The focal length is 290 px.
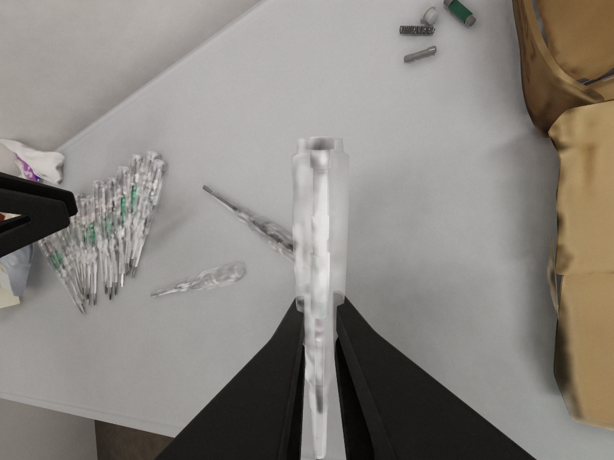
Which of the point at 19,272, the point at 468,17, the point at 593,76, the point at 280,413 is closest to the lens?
the point at 280,413

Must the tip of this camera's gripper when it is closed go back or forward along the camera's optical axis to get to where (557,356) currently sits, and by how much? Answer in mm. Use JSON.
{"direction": "forward", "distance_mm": 22}

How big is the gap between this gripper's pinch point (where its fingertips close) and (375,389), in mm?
60

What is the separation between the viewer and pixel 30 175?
0.47 meters

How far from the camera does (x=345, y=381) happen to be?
92mm

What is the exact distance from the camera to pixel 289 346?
7.4 cm

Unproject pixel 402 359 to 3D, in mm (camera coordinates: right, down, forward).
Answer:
(20, 28, 63)

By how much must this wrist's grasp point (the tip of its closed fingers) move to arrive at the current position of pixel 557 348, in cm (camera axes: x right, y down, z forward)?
(11.0, 2.5, 2.1)

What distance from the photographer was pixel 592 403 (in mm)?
132

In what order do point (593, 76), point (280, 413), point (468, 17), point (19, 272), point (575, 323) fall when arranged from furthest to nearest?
point (19, 272), point (468, 17), point (575, 323), point (593, 76), point (280, 413)

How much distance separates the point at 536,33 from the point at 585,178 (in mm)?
61

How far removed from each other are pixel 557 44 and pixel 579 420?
0.17 m

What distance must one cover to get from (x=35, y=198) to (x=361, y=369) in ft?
0.60

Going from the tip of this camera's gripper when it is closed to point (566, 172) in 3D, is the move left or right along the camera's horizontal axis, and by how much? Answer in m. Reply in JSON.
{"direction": "right", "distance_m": 0.102}

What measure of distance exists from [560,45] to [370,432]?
150mm

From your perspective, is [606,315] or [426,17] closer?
[606,315]

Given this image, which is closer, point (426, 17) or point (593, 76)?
point (593, 76)

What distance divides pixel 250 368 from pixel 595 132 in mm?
151

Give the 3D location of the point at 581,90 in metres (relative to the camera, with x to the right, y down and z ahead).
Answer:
(0.107, -0.054, 0.114)

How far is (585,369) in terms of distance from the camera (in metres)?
0.13

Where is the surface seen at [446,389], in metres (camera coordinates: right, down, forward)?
(0.025, 0.029, 0.053)

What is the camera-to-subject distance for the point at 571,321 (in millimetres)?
130

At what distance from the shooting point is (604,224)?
119 millimetres

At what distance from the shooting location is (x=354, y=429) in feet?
0.27

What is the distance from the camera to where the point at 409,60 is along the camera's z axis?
19.5cm

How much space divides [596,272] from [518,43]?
12.9 centimetres
